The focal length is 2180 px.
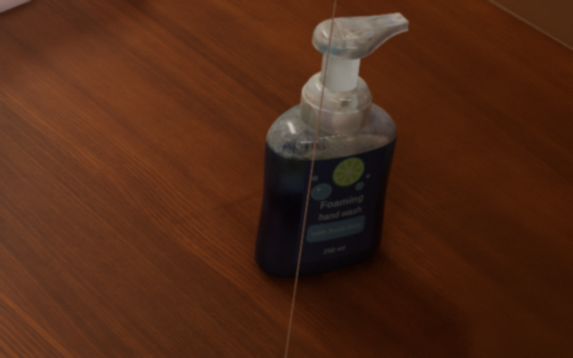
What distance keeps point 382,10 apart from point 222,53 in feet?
0.46

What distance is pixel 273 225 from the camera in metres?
1.30

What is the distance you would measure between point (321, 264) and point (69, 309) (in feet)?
0.51

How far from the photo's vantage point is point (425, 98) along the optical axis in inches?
59.59

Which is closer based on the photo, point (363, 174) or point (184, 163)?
point (363, 174)

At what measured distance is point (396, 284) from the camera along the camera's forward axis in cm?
133.3

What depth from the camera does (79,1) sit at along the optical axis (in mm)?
1580

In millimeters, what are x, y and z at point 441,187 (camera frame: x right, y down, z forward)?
(102, 6, 1424)

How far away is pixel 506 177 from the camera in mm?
1440

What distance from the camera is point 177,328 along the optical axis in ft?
4.19

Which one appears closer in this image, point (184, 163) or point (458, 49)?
point (184, 163)

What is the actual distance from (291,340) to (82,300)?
0.13 metres

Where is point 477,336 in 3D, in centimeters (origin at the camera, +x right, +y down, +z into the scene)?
(11.4, 9.4, 129.7)

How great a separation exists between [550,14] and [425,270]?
32.2cm

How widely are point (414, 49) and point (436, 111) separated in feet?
0.27

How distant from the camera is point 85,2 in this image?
5.182ft

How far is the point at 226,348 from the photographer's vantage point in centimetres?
126.6

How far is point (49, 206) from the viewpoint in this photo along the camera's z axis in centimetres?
136.7

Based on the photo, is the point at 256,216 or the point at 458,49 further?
the point at 458,49

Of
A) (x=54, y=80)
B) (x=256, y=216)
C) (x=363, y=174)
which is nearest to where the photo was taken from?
(x=363, y=174)

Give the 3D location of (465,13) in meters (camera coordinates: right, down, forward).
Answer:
(0.133, -0.123, 1.616)

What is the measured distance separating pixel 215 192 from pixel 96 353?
182mm

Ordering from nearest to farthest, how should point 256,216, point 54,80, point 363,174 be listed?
point 363,174 → point 256,216 → point 54,80
